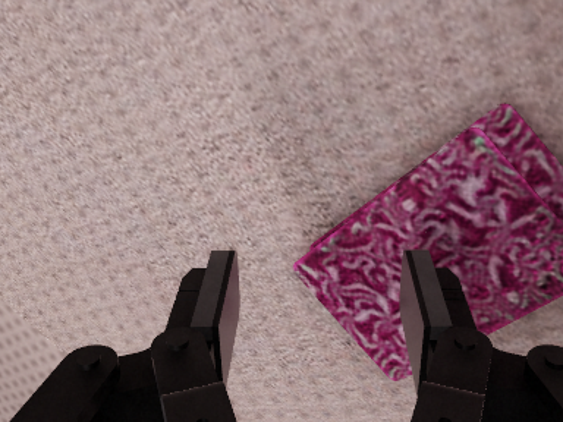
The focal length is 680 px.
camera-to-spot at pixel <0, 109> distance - 28 cm
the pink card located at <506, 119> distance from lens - 19 cm
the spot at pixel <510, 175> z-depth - 19 cm
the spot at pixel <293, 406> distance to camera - 28 cm
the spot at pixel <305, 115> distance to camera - 22 cm
